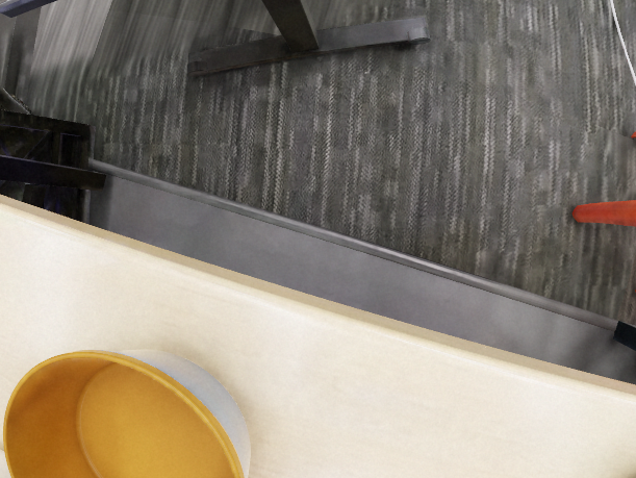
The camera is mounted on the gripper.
point x=356, y=360 depth from viewpoint:
9 in
point x=543, y=203 depth (from camera):
45 in
point x=159, y=206 depth (from camera):
50 in
lens-to-point x=502, y=71 distance:
45 in
depth to point x=346, y=82:
47 in
point x=314, y=203 observed depth:
48 in
